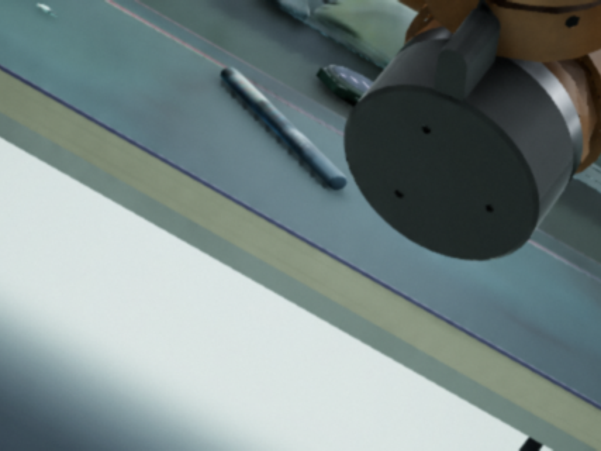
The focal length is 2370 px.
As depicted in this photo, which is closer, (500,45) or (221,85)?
(500,45)

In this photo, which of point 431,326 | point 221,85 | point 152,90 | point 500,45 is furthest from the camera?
point 221,85

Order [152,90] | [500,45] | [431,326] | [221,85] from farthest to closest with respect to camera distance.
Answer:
[221,85], [152,90], [431,326], [500,45]

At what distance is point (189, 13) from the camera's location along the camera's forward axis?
165.4 centimetres

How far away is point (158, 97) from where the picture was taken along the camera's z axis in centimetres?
139.2

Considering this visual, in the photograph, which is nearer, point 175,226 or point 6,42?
point 6,42

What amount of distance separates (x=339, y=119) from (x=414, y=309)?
0.957 ft

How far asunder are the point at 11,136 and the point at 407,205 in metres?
0.541

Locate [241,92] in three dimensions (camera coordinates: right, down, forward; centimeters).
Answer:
(-3.7, -8.3, 147.6)

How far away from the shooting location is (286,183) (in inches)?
53.96

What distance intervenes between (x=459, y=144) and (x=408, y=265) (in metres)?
0.325

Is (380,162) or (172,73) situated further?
(172,73)

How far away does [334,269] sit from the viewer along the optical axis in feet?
4.271

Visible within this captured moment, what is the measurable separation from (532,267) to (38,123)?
13.98 inches

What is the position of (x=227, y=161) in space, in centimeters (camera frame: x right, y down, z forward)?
(-4.2, -3.6, 135.0)

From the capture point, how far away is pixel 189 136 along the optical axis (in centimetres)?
135.6

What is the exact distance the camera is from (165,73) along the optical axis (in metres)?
1.446

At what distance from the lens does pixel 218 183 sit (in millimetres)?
1303

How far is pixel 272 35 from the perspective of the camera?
1722mm

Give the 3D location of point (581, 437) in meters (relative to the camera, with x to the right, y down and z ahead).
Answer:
(0.156, 0.117, 1.311)

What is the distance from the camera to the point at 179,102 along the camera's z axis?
1407 millimetres

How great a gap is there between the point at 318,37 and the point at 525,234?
0.769m

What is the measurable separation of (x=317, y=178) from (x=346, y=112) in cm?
22.7
